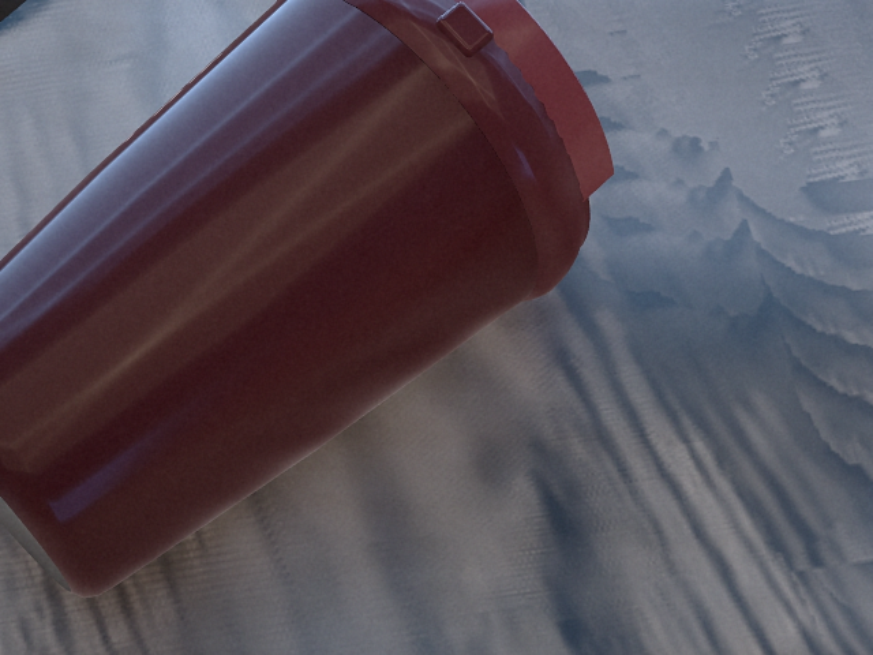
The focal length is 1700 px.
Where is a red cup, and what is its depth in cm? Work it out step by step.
Location: (116, 309)
Edge pixels: (113, 150), (325, 443)
Size in the image = √((325 - 113)² + (443 - 150)²) = 362 px
Physical size ≈ 7.2 cm
Depth = focal length · physical size / size in the image = 1700 · 7.2 / 362 = 33.8 cm
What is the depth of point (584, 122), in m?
0.342
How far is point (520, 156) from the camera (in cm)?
33.3
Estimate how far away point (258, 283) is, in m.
0.318
